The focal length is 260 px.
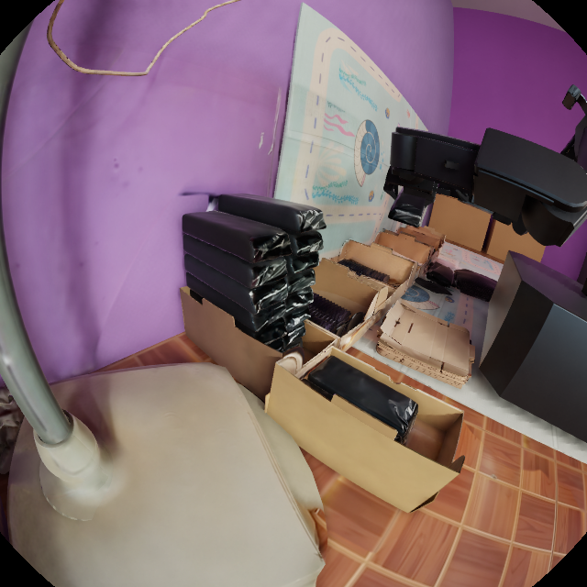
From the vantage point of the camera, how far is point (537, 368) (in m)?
0.30

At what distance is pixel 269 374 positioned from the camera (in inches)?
14.22

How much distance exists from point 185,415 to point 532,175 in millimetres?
515

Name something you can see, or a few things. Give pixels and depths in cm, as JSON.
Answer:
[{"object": "flattened cardboard box", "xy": [426, 328], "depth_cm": 56.8}]

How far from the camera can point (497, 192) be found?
25.2cm

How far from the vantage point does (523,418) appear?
34.6 centimetres

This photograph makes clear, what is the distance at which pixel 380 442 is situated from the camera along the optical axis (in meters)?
0.23

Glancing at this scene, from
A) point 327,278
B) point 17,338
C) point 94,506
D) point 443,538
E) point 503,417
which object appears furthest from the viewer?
point 327,278

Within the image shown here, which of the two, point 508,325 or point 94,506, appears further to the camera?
point 508,325

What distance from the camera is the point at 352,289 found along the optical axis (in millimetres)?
613

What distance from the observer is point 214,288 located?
397 millimetres

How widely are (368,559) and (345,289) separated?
55.2 cm

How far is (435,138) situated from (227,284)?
1.256ft

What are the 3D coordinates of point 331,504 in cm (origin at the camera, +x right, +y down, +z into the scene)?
(4.7, 26.0, 24.4)

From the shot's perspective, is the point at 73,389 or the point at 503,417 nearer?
the point at 73,389

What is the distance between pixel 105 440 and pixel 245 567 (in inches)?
7.85

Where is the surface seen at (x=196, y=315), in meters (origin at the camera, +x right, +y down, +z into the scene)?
(-0.173, 0.040, 0.443)

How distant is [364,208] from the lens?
0.92m
